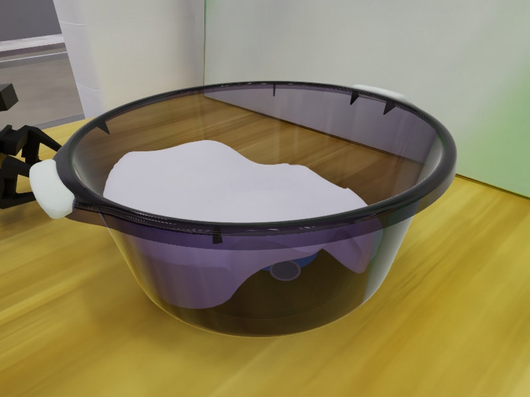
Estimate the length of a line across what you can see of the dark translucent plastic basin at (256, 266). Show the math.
Real size: about 25.7 cm
Edge pixels: (42, 209), (424, 209)
Size in pixels = 424 - 42 = 382 px
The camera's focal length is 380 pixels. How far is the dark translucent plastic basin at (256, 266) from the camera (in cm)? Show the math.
Distance = focal length * real size / size in pixels = 380 * 25.7 / 382 = 25.6 cm
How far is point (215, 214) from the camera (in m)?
0.33
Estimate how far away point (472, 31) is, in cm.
54.3
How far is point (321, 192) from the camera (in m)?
0.48
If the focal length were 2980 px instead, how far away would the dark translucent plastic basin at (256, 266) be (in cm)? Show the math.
Distance = focal length * real size / size in pixels = 2980 * 25.7 / 382 = 200.5 cm
